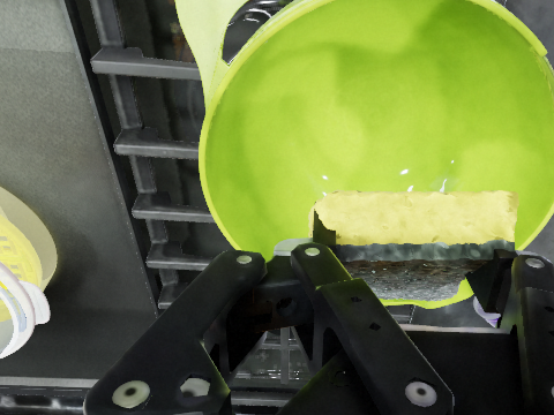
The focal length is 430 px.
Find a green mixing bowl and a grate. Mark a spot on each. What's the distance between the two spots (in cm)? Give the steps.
Green mixing bowl: pixel (402, 102), depth ~ 27.8 cm
Grate: pixel (140, 142), depth ~ 30.8 cm
Gap in the image plane ~ 18.5 cm
Depth gap = 30.8 - 27.8 = 3.0 cm
Distance = sqrt(gap in the image plane**2 + depth gap**2) = sqrt(18.5**2 + 3.0**2) = 18.7 cm
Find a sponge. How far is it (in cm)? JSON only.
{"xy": [402, 231], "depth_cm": 14.0}
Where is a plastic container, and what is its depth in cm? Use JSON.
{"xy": [31, 258], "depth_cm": 34.2}
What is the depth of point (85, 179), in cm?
33.3
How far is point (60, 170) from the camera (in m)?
0.33
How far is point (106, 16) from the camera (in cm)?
27.2
